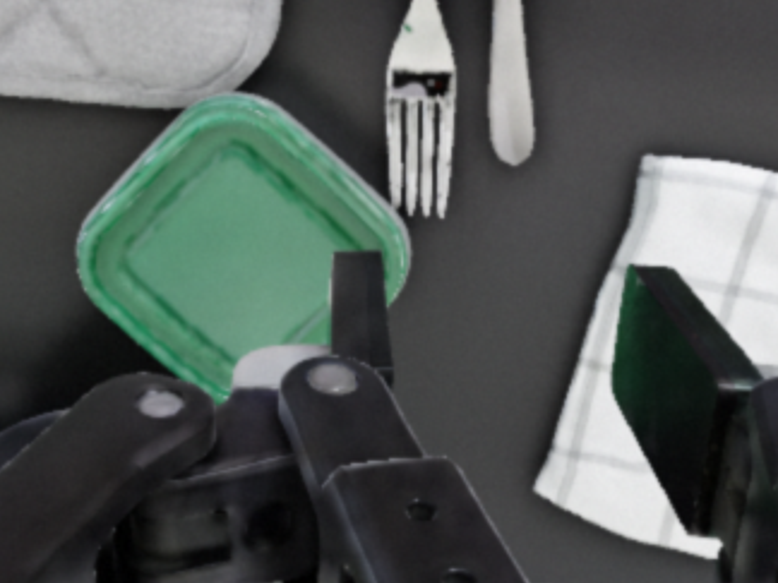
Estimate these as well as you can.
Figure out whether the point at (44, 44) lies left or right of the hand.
Left.
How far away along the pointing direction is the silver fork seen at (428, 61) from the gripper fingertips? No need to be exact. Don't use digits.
Twenty centimetres.
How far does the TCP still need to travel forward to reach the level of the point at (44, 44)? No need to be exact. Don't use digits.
Twenty-one centimetres.
